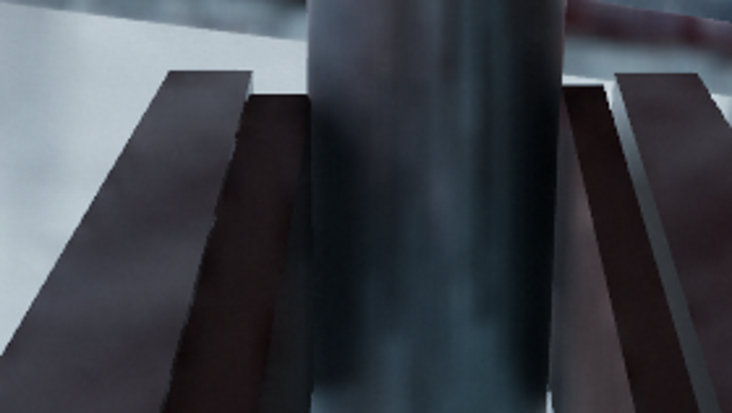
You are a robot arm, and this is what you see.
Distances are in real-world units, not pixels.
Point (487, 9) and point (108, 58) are 395 mm apart.
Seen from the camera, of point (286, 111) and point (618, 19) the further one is point (618, 19).
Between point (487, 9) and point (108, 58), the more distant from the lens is point (108, 58).
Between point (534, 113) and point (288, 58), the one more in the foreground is point (534, 113).
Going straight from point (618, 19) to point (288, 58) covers 248 mm.
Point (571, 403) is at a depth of 68 mm.
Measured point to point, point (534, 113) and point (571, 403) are 14 mm apart.
